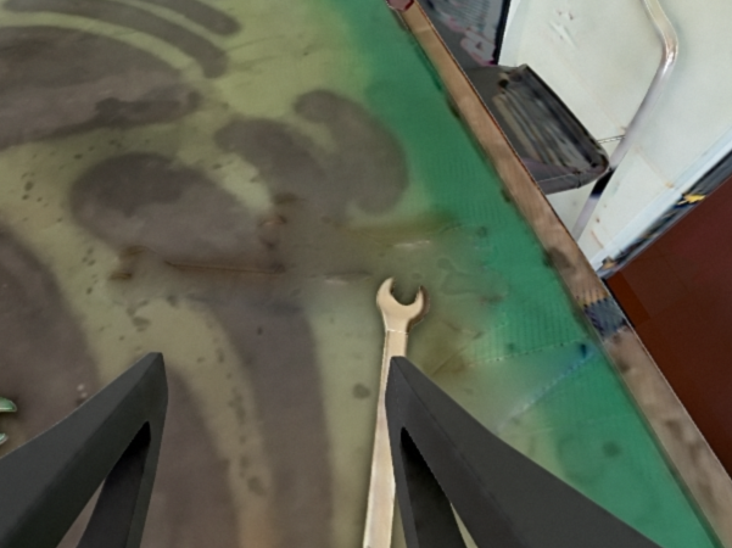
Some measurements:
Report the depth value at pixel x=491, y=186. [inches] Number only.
14.8
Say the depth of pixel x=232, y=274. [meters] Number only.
0.310
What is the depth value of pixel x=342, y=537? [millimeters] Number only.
248
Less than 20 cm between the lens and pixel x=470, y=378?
No.
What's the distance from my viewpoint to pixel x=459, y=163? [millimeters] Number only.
383
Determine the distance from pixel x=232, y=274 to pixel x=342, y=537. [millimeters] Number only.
165
